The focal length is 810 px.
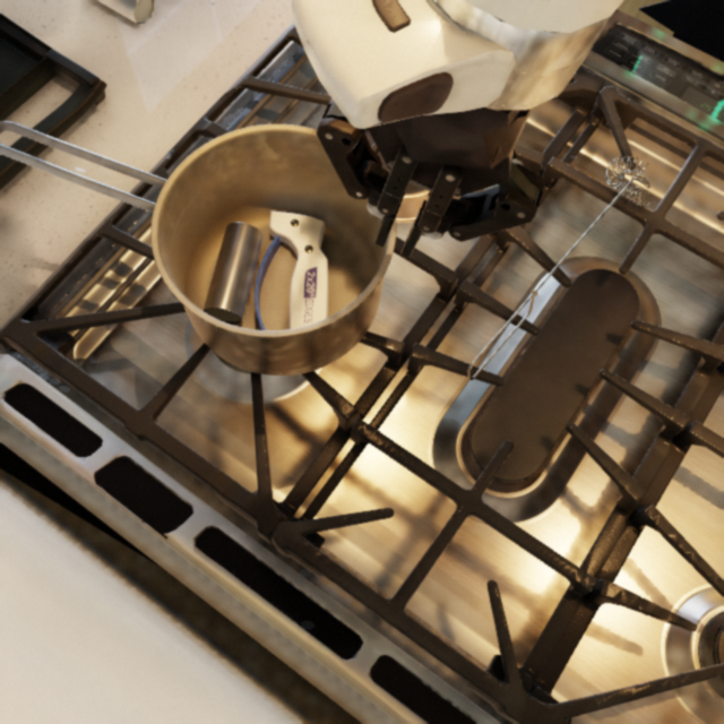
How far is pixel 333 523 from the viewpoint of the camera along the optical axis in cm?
59.5

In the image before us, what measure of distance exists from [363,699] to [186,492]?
0.651ft

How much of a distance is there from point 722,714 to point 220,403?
47.1cm

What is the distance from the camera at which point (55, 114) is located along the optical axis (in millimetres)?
751

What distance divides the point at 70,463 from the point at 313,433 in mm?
206

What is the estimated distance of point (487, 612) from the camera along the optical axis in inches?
25.51

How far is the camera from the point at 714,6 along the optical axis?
1010mm

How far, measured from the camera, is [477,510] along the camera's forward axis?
0.601 meters

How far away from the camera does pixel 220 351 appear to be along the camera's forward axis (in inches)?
24.04

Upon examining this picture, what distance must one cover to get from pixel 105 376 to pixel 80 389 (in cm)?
8.5

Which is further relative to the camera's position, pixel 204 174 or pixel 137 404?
pixel 137 404

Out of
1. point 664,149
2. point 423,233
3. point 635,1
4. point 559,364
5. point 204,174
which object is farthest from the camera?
point 635,1

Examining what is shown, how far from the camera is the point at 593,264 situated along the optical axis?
0.762m

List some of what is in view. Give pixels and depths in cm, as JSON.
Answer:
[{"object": "small coil whisk", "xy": [481, 354], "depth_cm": 62.1}, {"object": "knife sharpener", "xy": [312, 259], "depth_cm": 65.8}, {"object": "metal cylinder", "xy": [235, 267], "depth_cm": 63.4}]

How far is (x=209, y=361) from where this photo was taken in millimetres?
711

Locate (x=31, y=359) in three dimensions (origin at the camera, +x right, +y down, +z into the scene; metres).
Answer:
(-0.271, -0.002, 0.660)

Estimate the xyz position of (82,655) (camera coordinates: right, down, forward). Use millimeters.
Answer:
(-83, 87, 239)

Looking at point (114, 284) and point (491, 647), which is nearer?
point (491, 647)
